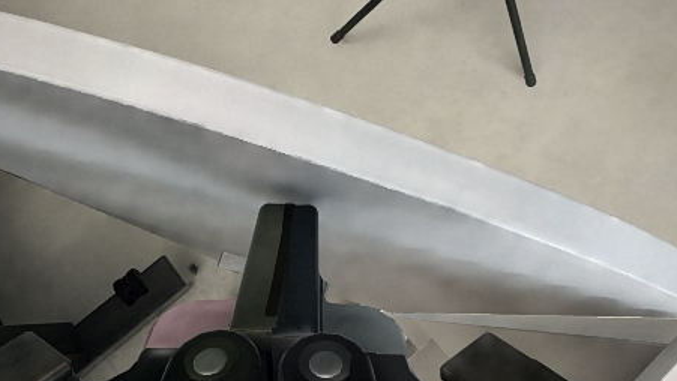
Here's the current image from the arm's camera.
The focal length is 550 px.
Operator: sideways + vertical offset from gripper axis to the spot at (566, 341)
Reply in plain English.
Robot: Adjust 9.1 cm to the right and 7.8 cm down.
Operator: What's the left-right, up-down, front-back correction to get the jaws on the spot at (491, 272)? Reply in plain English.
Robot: The fingertips need to go 4.7 cm to the right, 1.8 cm down and 1.3 cm forward.
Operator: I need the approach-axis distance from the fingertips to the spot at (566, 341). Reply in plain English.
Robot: It's 5.2 cm.
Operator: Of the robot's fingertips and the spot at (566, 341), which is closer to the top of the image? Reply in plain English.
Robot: The robot's fingertips are nearer the top of the image than the spot at (566, 341).
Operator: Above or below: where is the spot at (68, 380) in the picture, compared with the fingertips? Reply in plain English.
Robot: The spot at (68, 380) appears below the fingertips in the picture.
